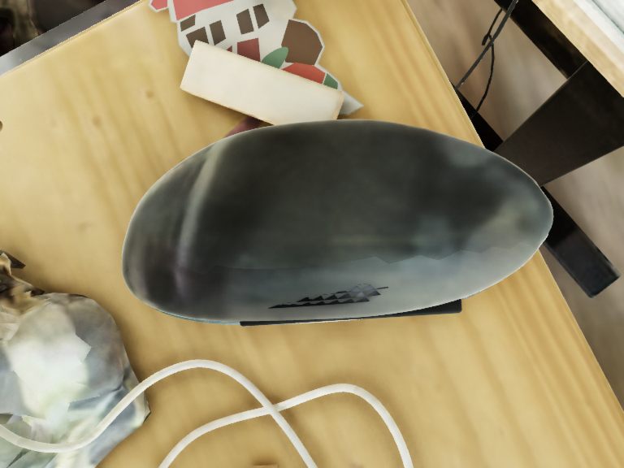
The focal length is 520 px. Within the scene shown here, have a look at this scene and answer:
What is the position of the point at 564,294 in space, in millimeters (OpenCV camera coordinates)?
(549, 132, 1129)

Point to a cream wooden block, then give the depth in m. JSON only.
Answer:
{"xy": [288, 101], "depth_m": 0.241}

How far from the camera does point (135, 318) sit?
0.850ft

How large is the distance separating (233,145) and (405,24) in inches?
4.43

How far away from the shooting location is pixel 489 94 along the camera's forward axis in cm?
117.7

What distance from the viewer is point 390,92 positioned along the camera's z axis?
25.3 cm

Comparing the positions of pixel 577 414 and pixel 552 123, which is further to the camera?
pixel 552 123

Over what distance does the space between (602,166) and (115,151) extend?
114.8 cm

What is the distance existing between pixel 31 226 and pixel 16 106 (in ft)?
0.212

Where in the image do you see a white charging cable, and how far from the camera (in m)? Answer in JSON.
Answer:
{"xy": [283, 422], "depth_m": 0.239}

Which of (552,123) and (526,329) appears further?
(552,123)

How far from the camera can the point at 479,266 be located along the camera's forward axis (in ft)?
0.616

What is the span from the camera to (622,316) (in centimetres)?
111.2

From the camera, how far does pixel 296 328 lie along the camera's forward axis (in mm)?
250

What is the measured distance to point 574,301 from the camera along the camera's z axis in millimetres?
1126

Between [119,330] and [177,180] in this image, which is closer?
[177,180]

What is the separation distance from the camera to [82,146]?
10.58 inches

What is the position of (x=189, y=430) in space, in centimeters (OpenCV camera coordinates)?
(-5.9, 9.5, 25.2)

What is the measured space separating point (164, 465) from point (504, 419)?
16.1cm
